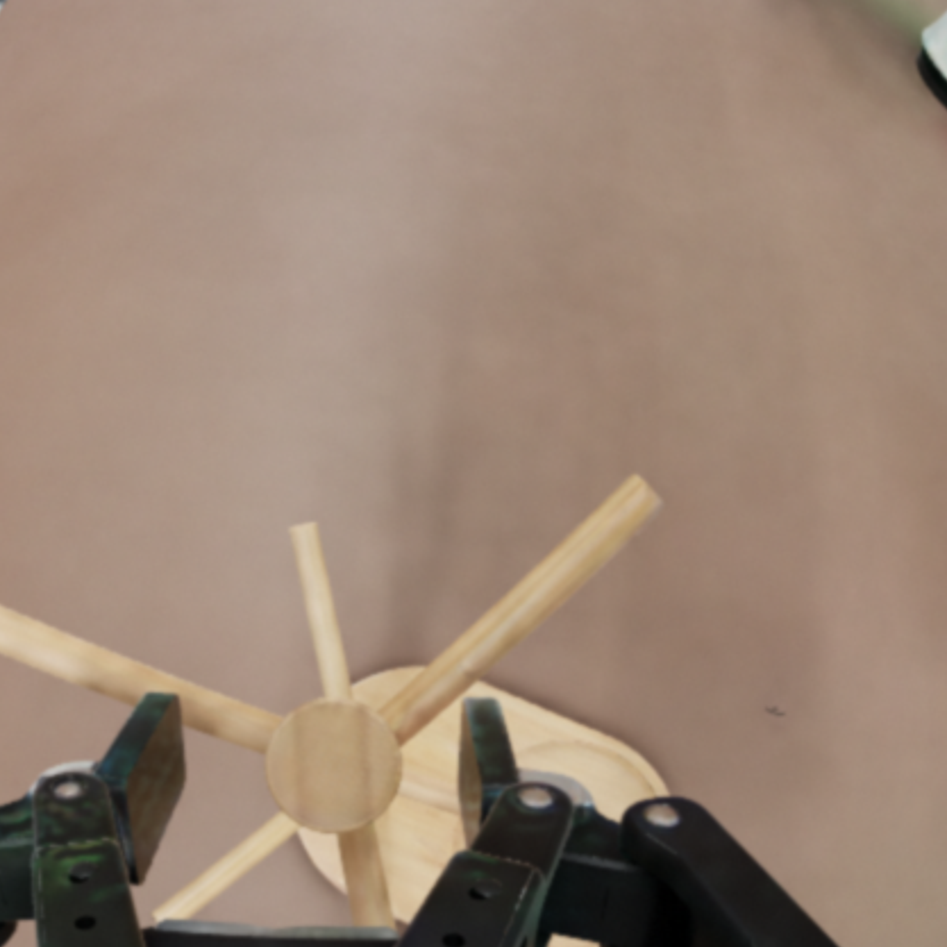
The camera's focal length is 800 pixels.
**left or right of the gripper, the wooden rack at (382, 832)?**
right

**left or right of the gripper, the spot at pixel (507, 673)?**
right

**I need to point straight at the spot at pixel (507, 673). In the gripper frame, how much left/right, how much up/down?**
8.5cm to the right, 9.7cm down

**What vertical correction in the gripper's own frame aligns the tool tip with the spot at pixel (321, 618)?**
1.4cm down

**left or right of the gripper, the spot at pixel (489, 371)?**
right

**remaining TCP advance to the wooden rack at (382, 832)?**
roughly 19.9cm

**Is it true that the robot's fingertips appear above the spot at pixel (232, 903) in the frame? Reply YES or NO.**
YES

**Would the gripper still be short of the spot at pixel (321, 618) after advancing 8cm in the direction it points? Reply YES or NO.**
YES

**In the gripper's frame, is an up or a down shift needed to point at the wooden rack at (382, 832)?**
down

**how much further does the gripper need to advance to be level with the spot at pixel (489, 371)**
roughly 34.8cm

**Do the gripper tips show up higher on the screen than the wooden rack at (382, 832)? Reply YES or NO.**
YES

